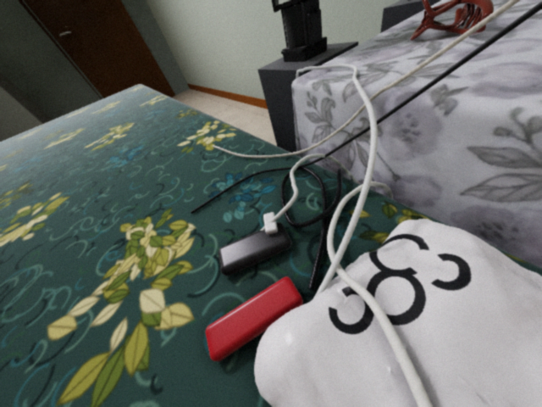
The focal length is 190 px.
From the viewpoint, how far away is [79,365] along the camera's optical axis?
14.7 cm

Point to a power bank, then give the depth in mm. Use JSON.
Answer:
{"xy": [274, 244], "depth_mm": 162}

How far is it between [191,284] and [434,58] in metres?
0.275

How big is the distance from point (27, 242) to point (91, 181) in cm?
14.0

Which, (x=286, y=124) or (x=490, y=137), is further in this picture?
(x=286, y=124)

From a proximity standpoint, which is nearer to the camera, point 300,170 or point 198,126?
point 300,170

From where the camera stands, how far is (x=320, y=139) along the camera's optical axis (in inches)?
11.71

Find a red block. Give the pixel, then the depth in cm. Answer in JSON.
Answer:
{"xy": [270, 309], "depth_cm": 12.9}

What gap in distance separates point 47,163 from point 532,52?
0.959 metres

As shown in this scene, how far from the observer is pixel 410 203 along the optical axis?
22.9cm

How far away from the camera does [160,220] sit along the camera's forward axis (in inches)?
9.53

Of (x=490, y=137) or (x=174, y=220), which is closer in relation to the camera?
(x=490, y=137)

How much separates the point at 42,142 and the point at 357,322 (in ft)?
4.076

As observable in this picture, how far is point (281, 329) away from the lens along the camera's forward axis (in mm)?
101

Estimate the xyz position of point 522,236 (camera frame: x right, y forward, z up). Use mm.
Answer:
(206, 155, -27)

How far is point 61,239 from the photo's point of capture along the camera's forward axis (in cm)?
27.0

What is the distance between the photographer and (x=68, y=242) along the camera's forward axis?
0.261 metres

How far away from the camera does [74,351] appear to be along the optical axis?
0.155 m

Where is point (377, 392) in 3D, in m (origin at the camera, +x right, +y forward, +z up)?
(0.044, 0.079, -0.079)
